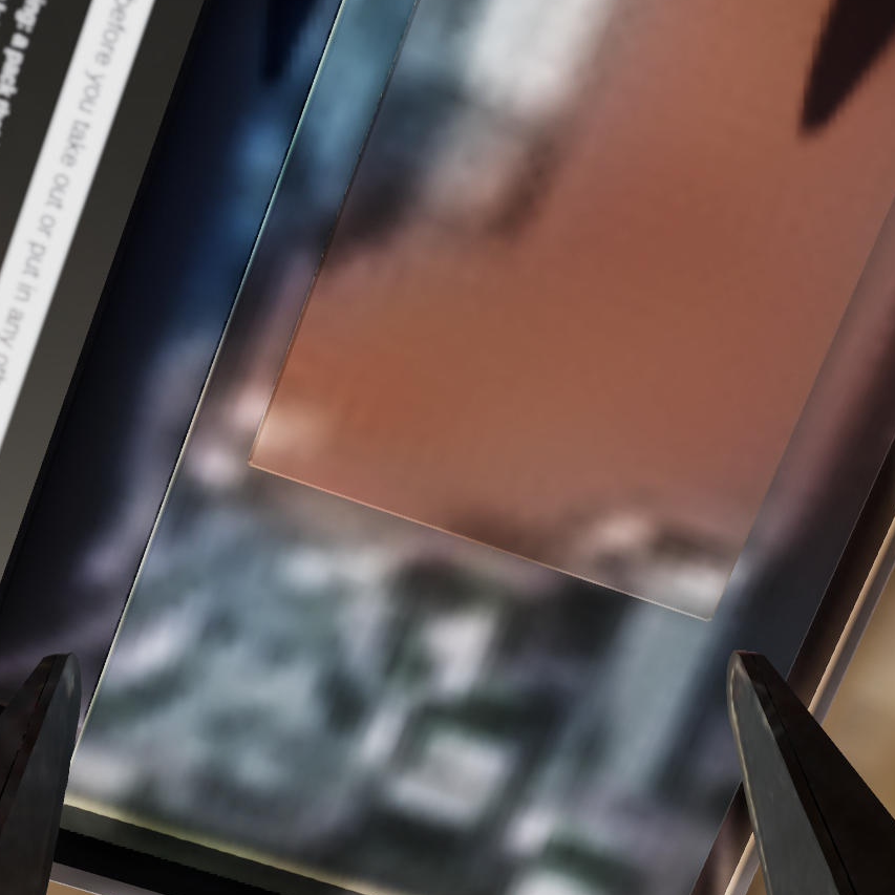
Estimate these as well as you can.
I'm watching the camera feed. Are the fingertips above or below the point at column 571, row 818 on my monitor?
Above.
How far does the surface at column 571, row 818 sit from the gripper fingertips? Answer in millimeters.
59 mm.
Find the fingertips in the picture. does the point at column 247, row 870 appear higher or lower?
Lower.
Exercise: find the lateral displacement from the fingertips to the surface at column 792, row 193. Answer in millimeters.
Right by 47 mm.
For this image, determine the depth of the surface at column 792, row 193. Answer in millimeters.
162 mm.
